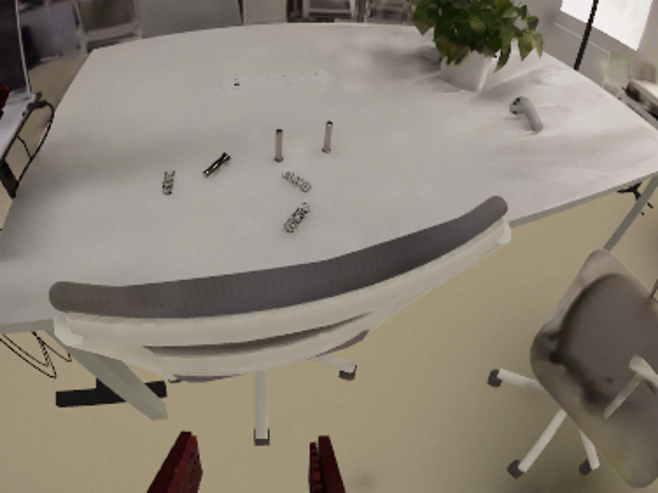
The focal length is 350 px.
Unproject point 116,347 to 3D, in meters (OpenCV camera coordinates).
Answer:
(-0.202, 0.103, 0.286)

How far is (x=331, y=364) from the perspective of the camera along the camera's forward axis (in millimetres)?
1030

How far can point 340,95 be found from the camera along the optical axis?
789 millimetres

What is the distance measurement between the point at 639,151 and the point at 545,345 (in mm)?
871

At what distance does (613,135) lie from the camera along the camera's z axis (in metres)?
0.941

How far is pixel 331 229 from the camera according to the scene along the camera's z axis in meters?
0.495

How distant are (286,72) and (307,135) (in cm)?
32.9

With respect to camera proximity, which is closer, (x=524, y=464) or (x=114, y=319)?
(x=114, y=319)

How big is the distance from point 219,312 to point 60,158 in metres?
0.602

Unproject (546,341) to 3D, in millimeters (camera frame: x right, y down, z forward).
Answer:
(530, 237, 721)

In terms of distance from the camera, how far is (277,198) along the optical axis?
20.68 inches

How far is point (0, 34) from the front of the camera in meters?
0.310

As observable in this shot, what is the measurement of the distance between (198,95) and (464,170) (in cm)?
61.9

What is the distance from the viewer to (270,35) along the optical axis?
1.098m

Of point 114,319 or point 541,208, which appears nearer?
point 114,319

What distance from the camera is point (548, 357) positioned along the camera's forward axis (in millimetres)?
693

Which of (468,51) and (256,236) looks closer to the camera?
(256,236)
